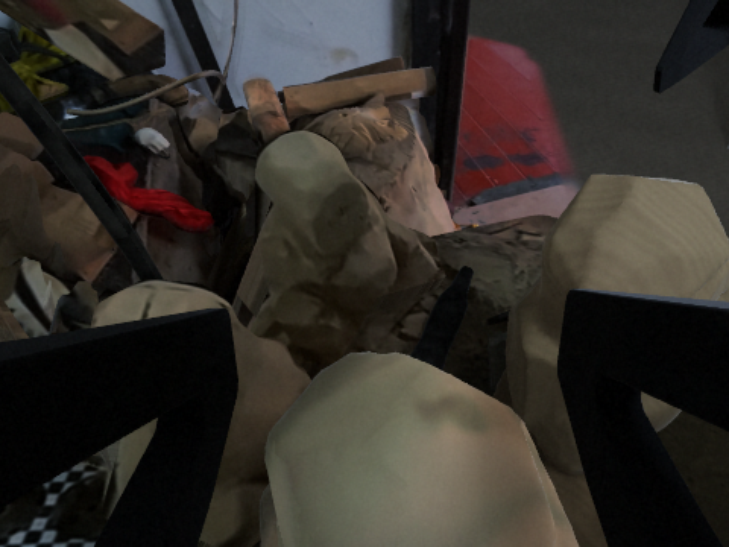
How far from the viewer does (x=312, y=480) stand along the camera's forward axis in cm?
8.6

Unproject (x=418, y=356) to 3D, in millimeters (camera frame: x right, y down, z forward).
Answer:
(34, 51, 328)

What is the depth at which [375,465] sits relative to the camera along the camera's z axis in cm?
8.1

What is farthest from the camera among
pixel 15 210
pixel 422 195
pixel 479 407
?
pixel 422 195

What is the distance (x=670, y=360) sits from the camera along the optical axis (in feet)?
0.159

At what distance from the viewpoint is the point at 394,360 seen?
102 mm

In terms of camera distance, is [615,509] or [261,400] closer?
[615,509]

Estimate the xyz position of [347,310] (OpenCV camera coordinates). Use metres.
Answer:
(-0.011, 0.024, 0.344)

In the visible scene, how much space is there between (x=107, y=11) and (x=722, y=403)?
0.973ft

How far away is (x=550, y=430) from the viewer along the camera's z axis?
0.233 meters

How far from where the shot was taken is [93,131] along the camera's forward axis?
27.00 inches

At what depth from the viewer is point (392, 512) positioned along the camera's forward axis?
78 mm

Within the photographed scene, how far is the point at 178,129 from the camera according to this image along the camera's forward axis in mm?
843

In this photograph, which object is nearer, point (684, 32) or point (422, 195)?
point (684, 32)

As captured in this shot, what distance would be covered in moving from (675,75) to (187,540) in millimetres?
262

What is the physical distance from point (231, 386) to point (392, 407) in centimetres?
2.6

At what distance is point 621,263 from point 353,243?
0.654ft

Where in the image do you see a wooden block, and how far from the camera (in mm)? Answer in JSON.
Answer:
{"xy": [413, 87], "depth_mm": 783}
